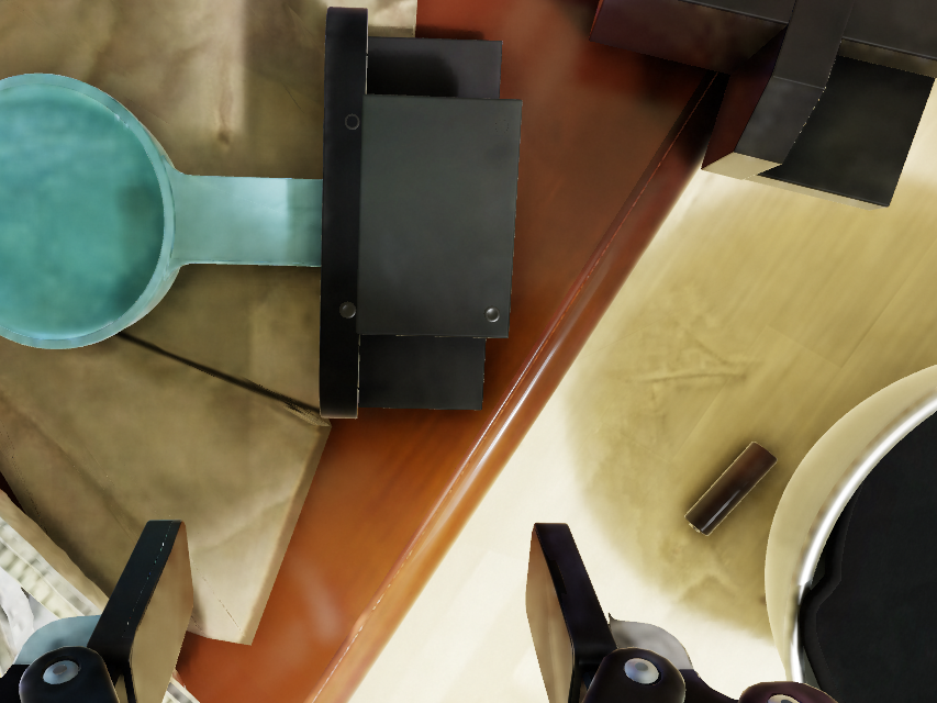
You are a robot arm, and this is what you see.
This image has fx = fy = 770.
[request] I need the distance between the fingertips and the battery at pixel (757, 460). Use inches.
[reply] 10.7 inches
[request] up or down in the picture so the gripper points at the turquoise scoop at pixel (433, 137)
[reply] up
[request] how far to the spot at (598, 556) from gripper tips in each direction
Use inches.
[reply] right: 4.6 inches, then down: 5.6 inches, then forward: 7.5 inches
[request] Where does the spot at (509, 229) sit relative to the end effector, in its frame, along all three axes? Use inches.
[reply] right: 1.4 inches, then up: 2.2 inches, then forward: 1.8 inches
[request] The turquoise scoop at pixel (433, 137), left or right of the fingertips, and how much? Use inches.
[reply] right: 0.7 inches
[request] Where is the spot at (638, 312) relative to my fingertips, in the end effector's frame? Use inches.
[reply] right: 5.2 inches, then down: 0.9 inches, then forward: 8.8 inches
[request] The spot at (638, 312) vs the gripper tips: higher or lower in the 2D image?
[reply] higher
